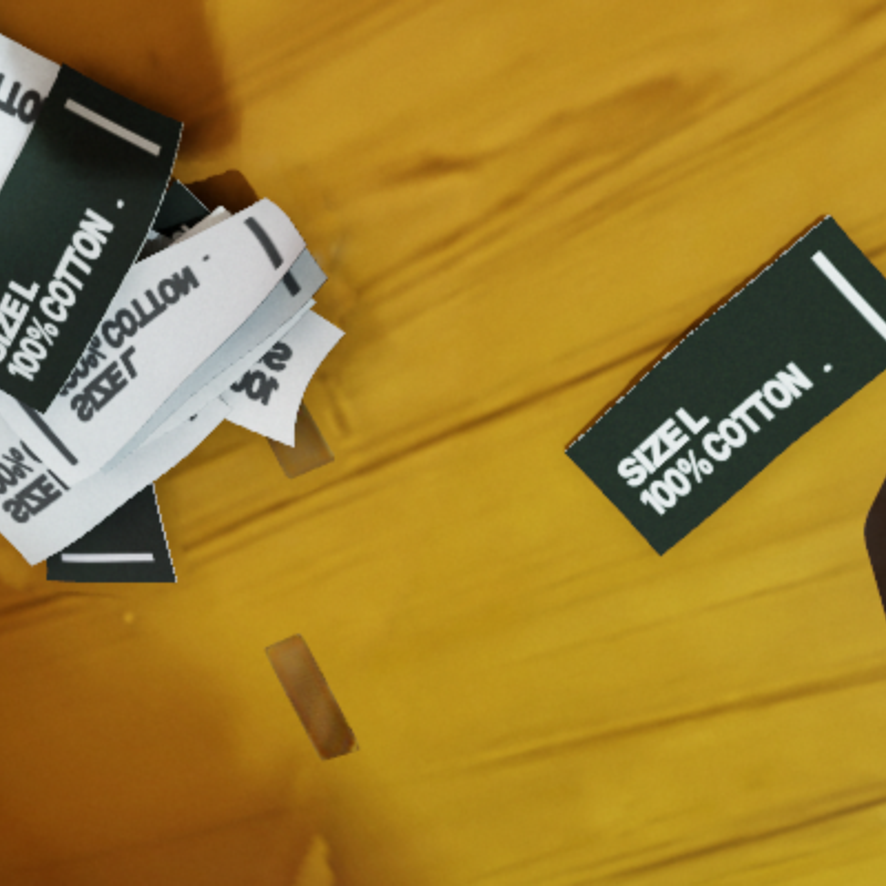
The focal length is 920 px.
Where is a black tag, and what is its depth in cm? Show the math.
Position in the image: (656, 437)
Opposite edges: (612, 502), (880, 272)
Size in the image = √((880 − 612)² + (502 − 272)²) = 353 px
Actual size ≈ 9.0 cm
Distance from the camera = focal length × actual size / size in the image = 920 × 9.0 / 353 = 23.5 cm
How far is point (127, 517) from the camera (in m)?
0.29
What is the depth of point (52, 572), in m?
0.30
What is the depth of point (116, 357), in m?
0.25
